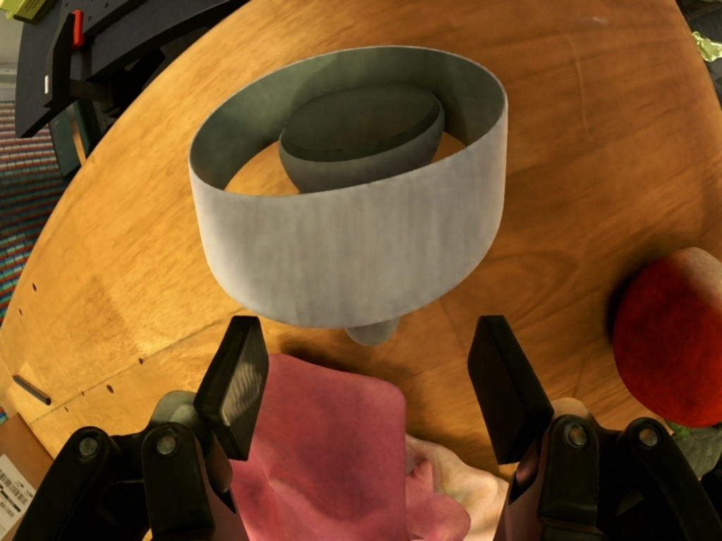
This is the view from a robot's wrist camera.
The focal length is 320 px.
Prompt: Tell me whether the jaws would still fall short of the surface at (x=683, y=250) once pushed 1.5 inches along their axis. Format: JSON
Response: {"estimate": false}

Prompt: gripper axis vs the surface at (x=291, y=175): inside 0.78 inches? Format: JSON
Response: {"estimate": false}

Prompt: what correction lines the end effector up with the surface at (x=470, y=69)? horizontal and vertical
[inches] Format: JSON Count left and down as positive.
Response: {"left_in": -1.0, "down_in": -2.9}

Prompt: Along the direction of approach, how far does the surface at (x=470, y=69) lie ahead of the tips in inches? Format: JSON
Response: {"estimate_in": 0.6}

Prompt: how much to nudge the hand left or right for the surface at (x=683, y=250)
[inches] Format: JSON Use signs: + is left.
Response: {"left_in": -6.3}

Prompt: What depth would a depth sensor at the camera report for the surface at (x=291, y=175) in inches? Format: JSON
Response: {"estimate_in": 3.5}

